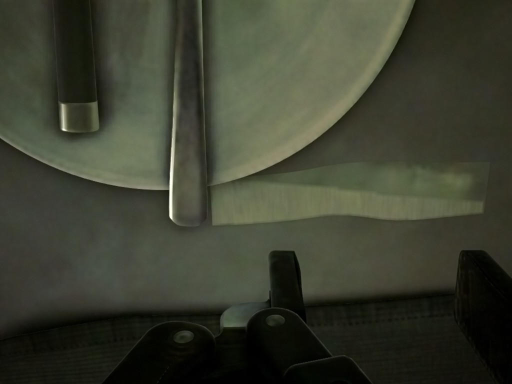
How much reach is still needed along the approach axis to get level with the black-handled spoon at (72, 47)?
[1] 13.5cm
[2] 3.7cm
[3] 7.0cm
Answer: 3
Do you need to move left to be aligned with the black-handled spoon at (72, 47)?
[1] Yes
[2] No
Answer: 1
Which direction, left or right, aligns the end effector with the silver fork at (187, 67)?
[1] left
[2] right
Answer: 1
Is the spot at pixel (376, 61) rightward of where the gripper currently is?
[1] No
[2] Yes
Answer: 2
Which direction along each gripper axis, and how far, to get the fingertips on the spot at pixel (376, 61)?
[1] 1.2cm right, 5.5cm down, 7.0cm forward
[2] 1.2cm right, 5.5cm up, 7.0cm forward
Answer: 2
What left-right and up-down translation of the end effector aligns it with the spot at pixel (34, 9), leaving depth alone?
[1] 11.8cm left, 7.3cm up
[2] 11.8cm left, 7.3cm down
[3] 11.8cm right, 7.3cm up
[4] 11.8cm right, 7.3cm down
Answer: 1
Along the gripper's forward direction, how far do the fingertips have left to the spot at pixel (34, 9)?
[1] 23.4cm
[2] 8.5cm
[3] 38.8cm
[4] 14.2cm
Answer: 2
